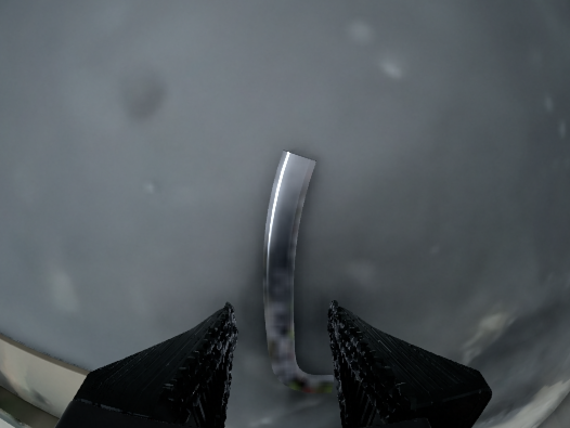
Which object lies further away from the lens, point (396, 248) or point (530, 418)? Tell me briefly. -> Point (530, 418) is more distant.
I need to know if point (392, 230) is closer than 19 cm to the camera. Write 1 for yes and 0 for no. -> 1
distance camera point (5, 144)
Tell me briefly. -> 10.6 cm from the camera.
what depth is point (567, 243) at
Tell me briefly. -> 13.3 cm, roughly.
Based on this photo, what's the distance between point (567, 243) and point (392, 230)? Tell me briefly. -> It's about 13.4 cm.
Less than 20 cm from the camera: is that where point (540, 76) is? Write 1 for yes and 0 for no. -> 1
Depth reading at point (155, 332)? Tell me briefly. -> Maybe 14.0 cm.
